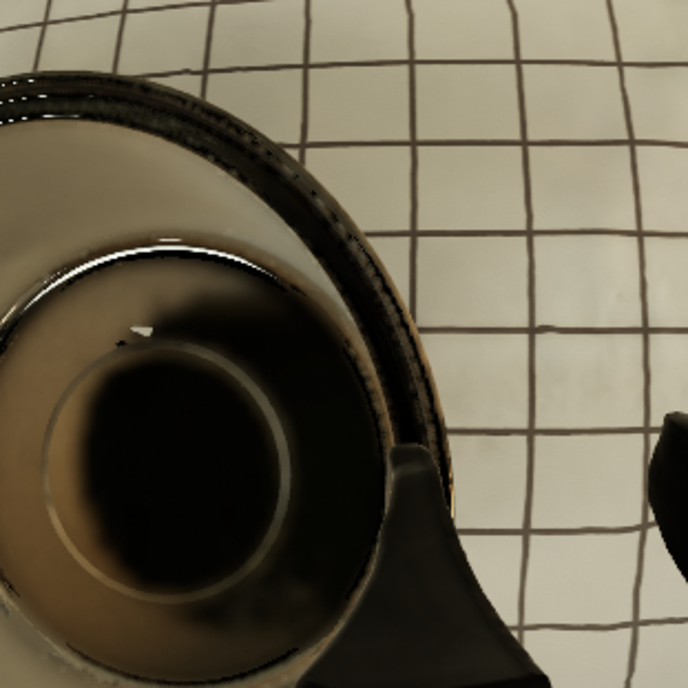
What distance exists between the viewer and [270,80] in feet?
0.965

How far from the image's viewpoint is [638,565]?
25.4 centimetres

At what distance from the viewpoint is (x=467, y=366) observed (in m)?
0.270

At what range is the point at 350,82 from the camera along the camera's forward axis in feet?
0.951

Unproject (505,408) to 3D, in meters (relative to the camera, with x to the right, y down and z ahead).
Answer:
(0.063, 0.025, 0.267)

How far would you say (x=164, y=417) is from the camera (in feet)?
0.917

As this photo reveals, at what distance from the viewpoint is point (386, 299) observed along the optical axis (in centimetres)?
14.8

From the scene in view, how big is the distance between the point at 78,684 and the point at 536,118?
30.9 cm

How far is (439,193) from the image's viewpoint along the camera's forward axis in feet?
0.918

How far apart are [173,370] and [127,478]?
5.0 cm

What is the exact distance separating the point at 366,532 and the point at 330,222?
150mm

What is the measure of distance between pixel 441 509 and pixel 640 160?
0.229 metres

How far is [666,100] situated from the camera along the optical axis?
27.2 cm

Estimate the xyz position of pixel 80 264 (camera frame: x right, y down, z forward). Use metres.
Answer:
(-0.115, -0.034, 0.289)

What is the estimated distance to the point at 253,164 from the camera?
0.162 metres

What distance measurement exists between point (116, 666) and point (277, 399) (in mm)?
138

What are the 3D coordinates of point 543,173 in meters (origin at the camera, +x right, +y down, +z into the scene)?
(0.084, -0.069, 0.276)

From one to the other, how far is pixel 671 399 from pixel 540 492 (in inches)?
2.51
